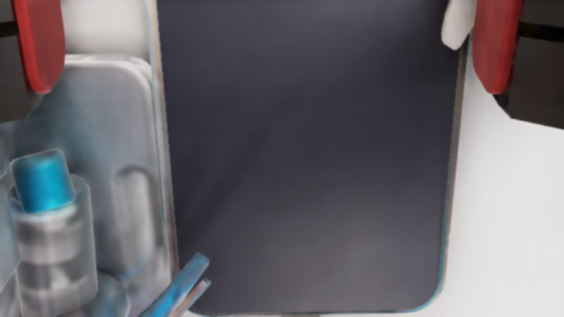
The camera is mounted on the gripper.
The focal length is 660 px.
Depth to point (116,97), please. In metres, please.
The depth is 0.183 metres.
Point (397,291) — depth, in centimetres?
The depth is 20.4 centimetres.
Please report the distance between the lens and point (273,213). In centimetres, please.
Looks like 19.2 centimetres.
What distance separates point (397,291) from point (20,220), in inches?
Approximately 4.4 inches.
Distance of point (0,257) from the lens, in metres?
I'd say 0.151 metres.
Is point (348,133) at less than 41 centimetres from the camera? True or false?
true
